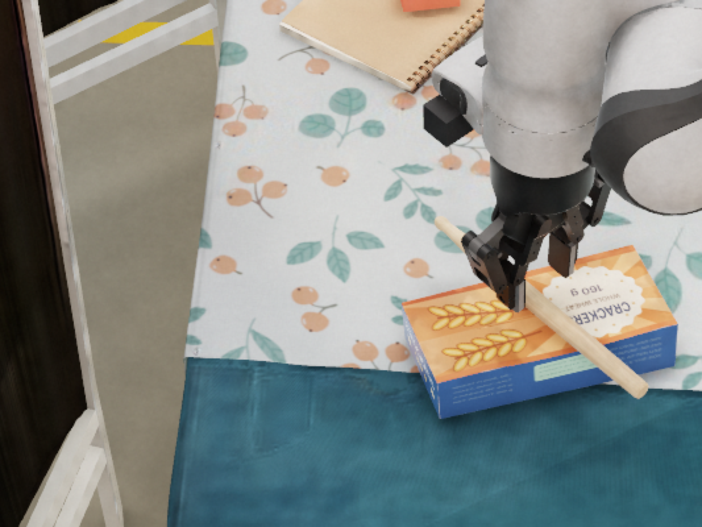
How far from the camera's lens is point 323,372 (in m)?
1.643

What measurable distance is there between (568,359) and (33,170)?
0.580m

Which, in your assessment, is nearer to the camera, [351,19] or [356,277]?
[356,277]

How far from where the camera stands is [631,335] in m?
1.593

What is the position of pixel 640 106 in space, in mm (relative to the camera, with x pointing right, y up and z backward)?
(178, 97, -1285)

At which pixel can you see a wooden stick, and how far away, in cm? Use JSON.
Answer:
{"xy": [634, 388], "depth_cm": 154.5}

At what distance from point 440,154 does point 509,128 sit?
1.225 ft

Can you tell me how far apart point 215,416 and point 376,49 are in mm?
409

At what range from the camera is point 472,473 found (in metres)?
1.577

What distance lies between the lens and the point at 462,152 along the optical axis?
1.787 metres

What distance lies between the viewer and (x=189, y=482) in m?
1.580

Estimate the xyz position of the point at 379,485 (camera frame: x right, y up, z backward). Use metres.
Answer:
(0.022, -0.167, -1.573)

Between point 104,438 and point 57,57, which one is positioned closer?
point 104,438

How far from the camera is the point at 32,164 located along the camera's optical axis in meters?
1.906

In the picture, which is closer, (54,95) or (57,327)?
(57,327)

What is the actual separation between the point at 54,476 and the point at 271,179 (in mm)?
544

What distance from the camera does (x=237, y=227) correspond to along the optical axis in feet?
5.709

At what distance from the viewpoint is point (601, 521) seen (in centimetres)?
154.6
